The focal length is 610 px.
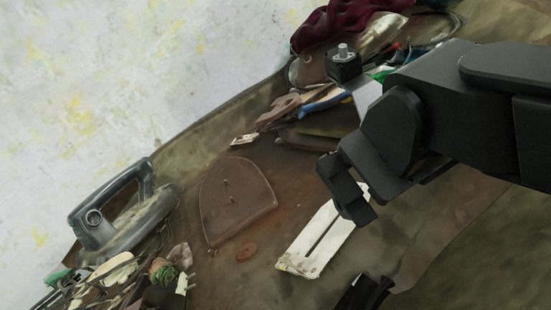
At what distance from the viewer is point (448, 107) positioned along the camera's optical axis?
391 mm

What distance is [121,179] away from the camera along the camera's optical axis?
1052 mm

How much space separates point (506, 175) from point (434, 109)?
6.2 centimetres

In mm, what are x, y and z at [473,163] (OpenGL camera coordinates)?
(129, -5, -398)

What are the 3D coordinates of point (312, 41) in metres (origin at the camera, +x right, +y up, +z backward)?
(0.067, 0.206, -1.111)

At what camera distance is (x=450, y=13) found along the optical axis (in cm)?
109.1

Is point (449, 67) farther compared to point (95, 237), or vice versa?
point (95, 237)

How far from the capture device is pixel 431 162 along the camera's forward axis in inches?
18.34

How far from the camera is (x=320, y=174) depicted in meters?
0.523

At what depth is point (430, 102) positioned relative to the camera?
1.330 ft

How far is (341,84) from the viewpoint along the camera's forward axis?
1.756ft

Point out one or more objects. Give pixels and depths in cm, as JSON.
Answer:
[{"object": "green wire coil", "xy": [165, 271], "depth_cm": 86.9}, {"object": "white slotted plate", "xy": [312, 267], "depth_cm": 76.2}, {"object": "brown base plate", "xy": [235, 191], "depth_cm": 99.5}, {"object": "black cable", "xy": [128, 281], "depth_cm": 89.2}]

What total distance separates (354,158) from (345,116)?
48.2 centimetres

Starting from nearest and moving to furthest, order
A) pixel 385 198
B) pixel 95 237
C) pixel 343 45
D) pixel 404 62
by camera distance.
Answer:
pixel 385 198 < pixel 343 45 < pixel 95 237 < pixel 404 62

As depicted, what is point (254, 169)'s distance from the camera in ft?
3.352

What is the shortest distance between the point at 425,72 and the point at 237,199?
1.975 ft

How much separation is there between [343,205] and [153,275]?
44.8 cm

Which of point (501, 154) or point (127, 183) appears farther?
point (127, 183)
